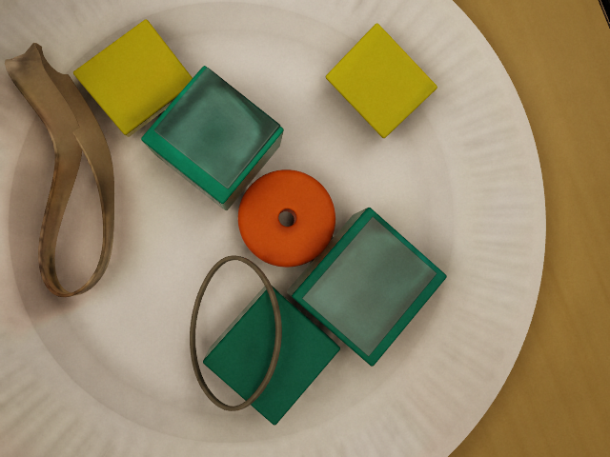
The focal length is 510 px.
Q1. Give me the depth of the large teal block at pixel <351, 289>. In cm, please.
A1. 17.1

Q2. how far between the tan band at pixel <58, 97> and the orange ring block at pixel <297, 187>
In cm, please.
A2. 8.8

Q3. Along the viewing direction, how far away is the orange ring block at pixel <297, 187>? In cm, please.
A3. 18.7

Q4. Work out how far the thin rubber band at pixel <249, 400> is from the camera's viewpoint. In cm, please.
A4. 16.3

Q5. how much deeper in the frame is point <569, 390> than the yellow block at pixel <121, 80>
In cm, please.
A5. 2.8

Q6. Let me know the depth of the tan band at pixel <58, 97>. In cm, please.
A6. 17.6

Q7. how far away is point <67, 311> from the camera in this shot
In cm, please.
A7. 18.6

